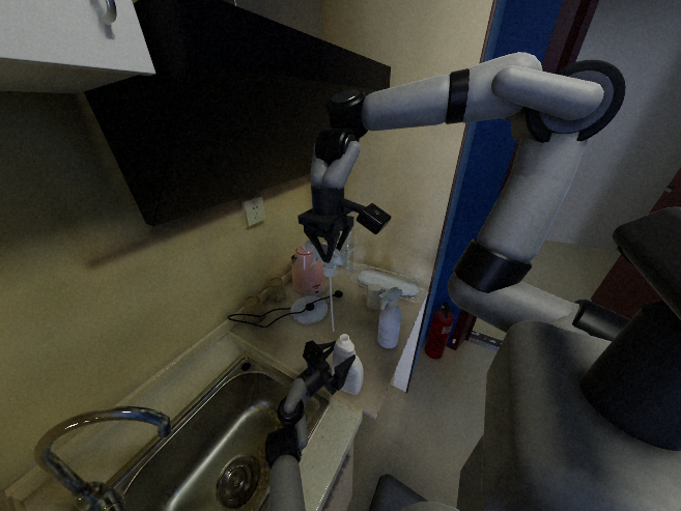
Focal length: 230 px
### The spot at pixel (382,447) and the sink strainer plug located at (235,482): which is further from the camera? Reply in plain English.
Farther: the spot at pixel (382,447)

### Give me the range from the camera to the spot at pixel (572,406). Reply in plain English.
8.2 in.

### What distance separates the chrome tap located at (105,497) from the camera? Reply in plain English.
Somewhere near 16.8 in.

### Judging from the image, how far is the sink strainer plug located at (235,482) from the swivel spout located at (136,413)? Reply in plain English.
18.5 in

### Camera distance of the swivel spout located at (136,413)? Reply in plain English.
Around 14.0 in.

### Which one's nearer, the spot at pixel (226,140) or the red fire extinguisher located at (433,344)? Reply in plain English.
The spot at pixel (226,140).

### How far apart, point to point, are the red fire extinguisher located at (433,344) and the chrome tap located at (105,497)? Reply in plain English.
Around 65.1 in.

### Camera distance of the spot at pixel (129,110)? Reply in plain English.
I'd estimate 14.9 in.

